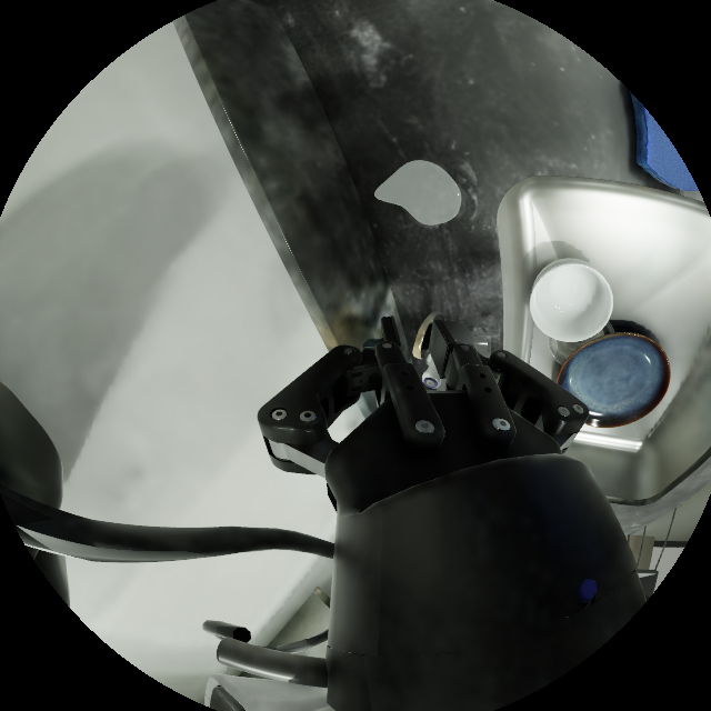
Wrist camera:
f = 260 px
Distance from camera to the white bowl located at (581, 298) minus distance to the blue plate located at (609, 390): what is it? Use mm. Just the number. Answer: -43
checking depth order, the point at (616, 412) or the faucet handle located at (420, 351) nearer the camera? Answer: faucet handle located at (420, 351)
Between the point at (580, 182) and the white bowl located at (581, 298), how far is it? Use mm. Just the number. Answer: 158
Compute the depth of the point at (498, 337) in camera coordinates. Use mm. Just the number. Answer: 240
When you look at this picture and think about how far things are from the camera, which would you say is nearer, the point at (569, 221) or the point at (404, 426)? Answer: point at (404, 426)
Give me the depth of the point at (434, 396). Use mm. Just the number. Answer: 96
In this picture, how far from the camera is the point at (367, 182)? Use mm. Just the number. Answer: 201
